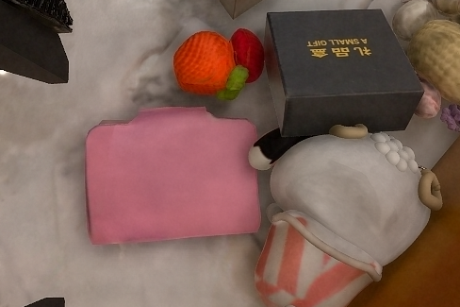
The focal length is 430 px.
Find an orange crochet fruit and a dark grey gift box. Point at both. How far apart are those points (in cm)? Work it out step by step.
Orange crochet fruit: at (237, 57), depth ≈ 25.6 cm
Dark grey gift box: at (364, 53), depth ≈ 23.9 cm
Gap across the image ≈ 7.1 cm
Depth gap = 25.6 − 23.9 = 1.7 cm
Straight-line distance = √(gap across the image² + depth gap²) = √(7.1² + 1.7²) = 7.3 cm
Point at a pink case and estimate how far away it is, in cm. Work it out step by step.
Position in the image: (206, 159)
Edge pixels: (167, 106), (175, 238)
Size in pixels = √((175 − 167)² + (238 − 106)²) = 132 px
Real size ≈ 7.7 cm
Depth = focal length × real size / size in pixels = 430 × 7.7 / 132 = 25.1 cm
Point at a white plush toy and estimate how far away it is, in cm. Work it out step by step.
Position in the image: (326, 250)
Edge pixels: (342, 125), (351, 300)
Size in pixels = √((351 − 342)² + (300 − 125)²) = 175 px
Real size ≈ 8.9 cm
Depth = focal length × real size / size in pixels = 430 × 8.9 / 175 = 21.9 cm
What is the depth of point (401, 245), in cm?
22.6
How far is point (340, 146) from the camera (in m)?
0.224
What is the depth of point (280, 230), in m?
0.228
